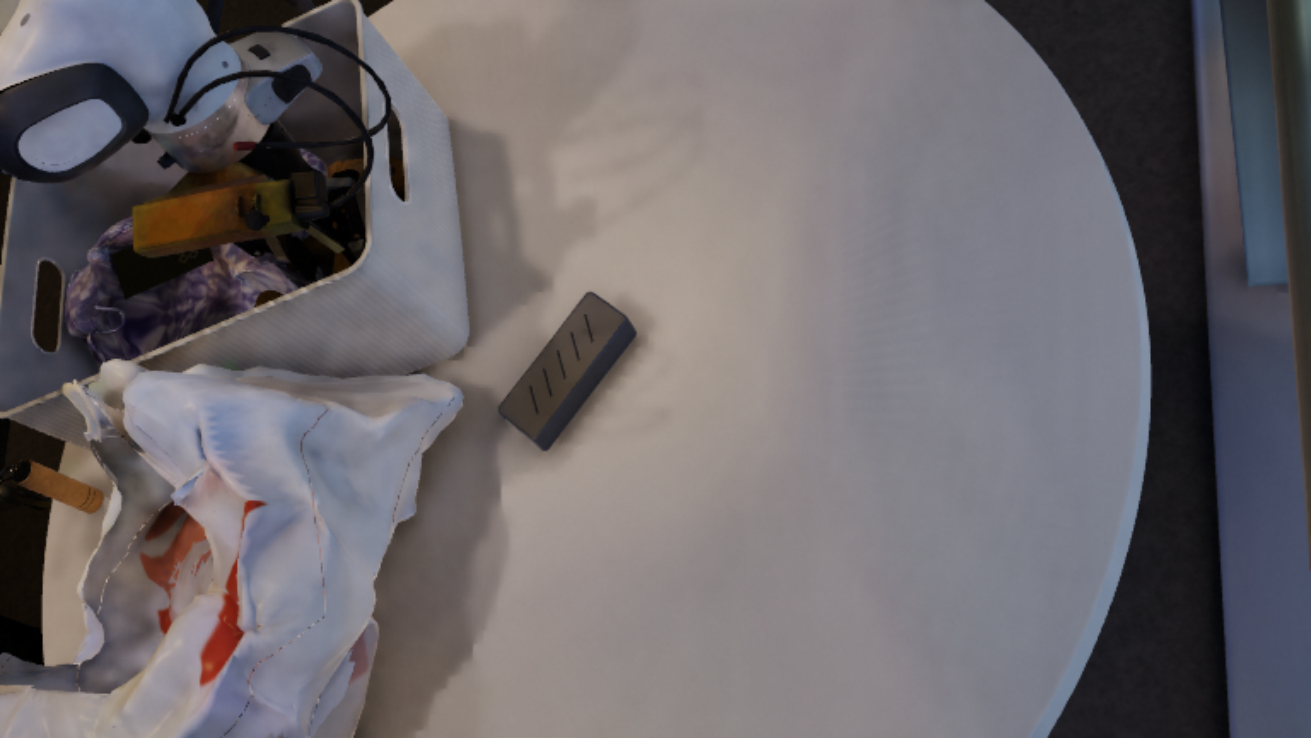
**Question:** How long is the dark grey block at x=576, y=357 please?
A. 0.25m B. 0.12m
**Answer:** B

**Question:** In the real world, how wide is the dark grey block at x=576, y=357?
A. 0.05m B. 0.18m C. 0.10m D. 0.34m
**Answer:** A

